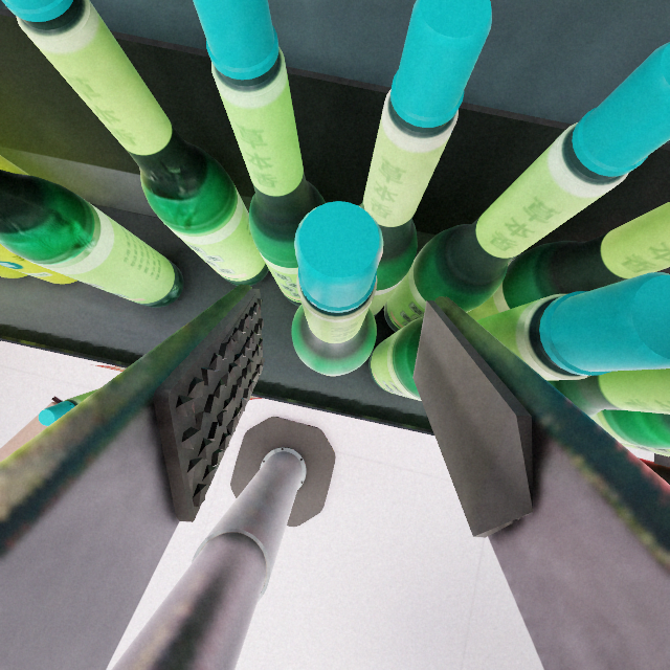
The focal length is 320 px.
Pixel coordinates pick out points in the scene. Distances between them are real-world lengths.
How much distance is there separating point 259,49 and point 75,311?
0.322 meters

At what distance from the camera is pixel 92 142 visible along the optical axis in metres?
0.217

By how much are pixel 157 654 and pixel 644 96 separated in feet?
2.073

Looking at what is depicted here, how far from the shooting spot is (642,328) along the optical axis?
0.055 meters

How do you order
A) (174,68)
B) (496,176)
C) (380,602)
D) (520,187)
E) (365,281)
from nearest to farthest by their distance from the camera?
(365,281)
(520,187)
(174,68)
(496,176)
(380,602)

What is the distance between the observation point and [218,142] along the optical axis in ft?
0.623

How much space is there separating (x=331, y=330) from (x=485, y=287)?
10.2 centimetres

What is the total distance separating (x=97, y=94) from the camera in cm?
11.3

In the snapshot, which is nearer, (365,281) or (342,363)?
(365,281)

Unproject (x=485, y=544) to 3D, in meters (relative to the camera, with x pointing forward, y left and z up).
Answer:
(1.464, -0.687, -0.960)

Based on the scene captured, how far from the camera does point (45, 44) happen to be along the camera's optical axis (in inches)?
3.79

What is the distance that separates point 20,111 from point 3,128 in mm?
41

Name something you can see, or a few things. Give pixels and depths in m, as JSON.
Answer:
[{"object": "green glass bottle", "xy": [217, 228], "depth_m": 0.194}]

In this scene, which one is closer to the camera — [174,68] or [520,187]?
[520,187]

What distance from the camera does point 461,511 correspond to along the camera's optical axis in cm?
148.2

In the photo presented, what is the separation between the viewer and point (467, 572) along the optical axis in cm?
144.8

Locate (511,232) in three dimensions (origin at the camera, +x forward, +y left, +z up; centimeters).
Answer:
(11.9, -6.5, 3.8)

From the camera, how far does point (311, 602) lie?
1.425 meters
